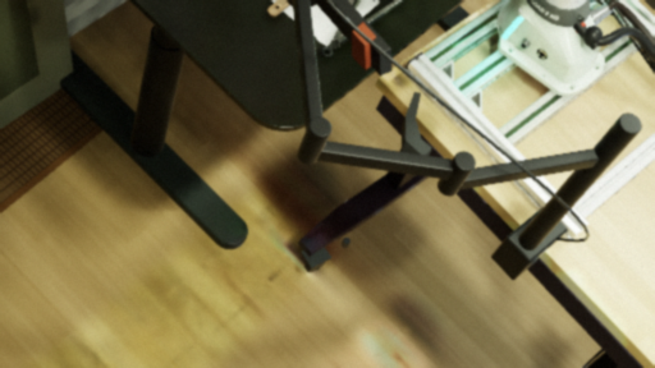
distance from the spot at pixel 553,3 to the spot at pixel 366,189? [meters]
Around 0.85 m

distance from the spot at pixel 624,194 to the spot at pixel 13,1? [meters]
Around 1.36 m

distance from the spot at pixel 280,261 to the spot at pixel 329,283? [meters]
Around 0.13 m

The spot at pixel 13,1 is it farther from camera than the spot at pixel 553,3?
Yes

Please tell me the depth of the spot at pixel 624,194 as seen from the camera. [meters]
Around 2.25 m

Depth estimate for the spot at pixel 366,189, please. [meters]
Around 2.90 m

